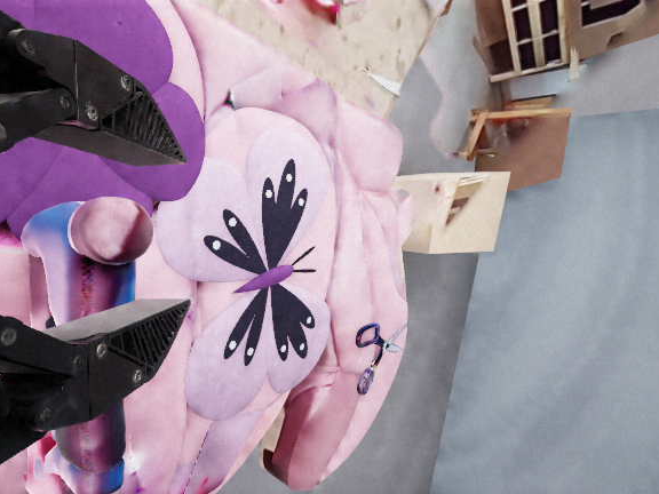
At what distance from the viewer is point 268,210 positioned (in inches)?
18.91

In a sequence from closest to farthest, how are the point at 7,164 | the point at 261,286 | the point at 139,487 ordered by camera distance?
the point at 7,164 → the point at 139,487 → the point at 261,286

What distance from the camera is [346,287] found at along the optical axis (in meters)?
0.636

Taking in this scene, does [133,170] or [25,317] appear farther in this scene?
[133,170]

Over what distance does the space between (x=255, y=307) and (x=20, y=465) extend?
263mm

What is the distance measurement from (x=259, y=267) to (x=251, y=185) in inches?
4.02

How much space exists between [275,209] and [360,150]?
0.220m

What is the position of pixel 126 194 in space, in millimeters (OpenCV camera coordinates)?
(-183, -47, 334)

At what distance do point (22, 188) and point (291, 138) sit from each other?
0.305 meters

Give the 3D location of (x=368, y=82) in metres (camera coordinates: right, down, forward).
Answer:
(0.078, -0.333, 0.780)

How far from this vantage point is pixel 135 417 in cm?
35.4

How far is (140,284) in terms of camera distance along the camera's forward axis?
1.146ft

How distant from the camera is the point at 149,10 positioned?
1.091ft

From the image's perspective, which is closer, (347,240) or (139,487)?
(139,487)

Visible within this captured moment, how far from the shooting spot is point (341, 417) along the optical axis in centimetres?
67.0

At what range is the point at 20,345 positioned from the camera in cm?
8.8

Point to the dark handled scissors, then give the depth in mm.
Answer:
[376,341], 713 mm

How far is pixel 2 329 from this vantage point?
0.274 ft
